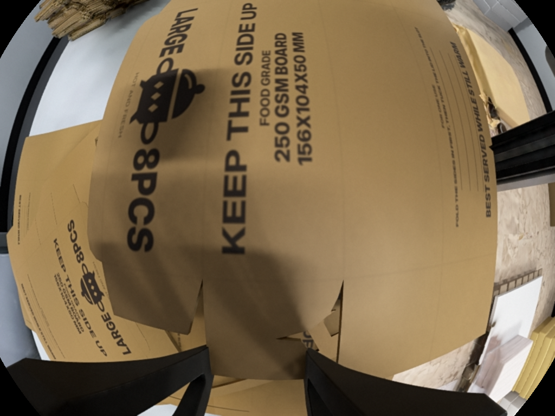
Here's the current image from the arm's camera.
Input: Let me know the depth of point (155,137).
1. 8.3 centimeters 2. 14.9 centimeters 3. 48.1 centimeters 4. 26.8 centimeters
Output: 1
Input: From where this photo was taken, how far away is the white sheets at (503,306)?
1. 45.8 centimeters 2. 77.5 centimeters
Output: 2
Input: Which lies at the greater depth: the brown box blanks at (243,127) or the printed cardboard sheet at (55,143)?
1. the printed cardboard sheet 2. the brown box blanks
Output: 1
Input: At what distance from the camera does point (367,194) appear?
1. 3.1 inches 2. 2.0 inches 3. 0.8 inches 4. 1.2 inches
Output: 1
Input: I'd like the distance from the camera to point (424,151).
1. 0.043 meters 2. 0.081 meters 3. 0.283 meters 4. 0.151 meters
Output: 2
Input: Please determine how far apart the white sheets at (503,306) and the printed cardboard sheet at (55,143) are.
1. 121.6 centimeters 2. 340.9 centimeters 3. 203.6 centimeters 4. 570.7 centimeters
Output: 3
